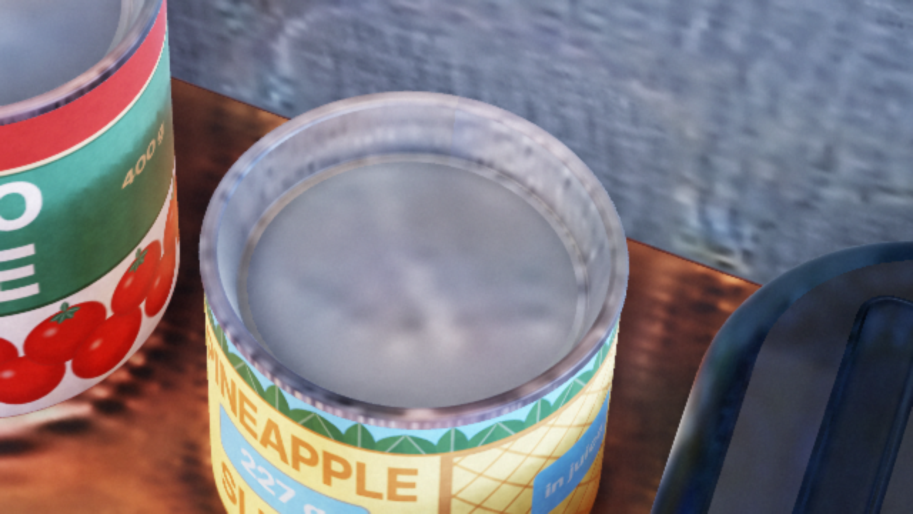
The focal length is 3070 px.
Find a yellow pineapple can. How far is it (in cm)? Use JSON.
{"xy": [394, 219], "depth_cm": 49.4}
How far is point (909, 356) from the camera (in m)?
0.485
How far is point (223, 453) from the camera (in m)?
0.501
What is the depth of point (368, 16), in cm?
53.9
